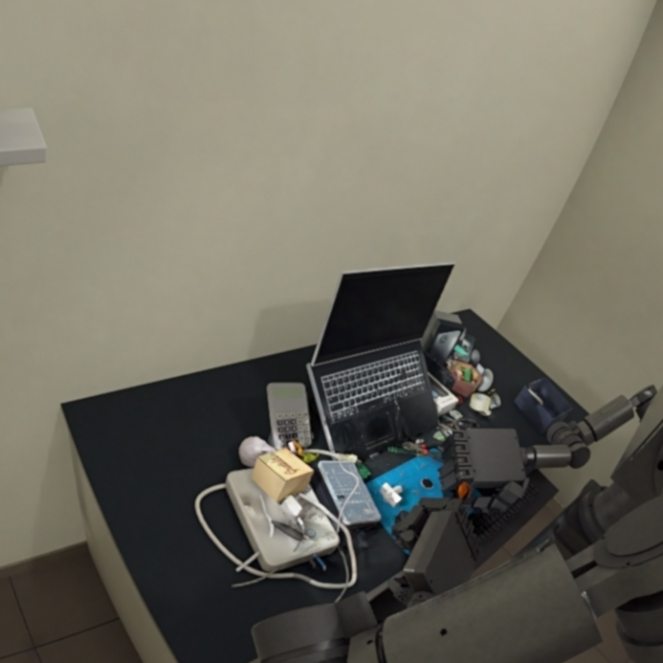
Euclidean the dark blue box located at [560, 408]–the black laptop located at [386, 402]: 706 mm
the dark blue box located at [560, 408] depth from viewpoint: 1483 mm
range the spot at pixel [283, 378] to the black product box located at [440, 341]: 502 mm
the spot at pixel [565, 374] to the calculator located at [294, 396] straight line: 1538 mm
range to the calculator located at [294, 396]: 1034 mm
